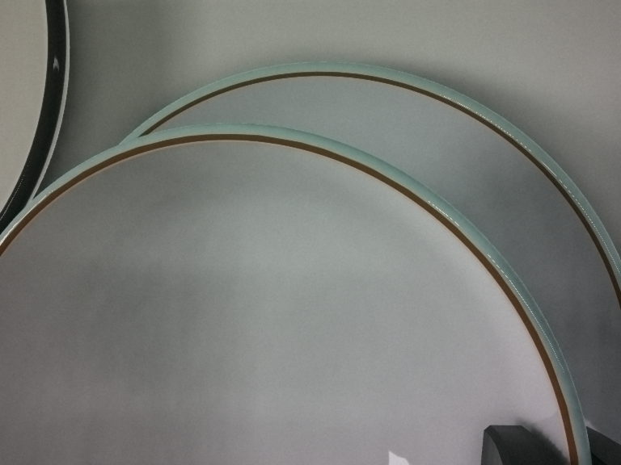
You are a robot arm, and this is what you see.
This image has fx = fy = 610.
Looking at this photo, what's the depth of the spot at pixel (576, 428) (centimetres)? approximately 9.7 centimetres
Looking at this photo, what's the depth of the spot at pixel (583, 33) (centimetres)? approximately 17.6 centimetres
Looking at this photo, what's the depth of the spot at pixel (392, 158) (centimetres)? approximately 17.9 centimetres
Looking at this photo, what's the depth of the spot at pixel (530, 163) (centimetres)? approximately 16.2 centimetres
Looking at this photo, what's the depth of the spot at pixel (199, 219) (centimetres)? approximately 14.0 centimetres
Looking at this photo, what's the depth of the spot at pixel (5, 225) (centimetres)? approximately 18.7 centimetres
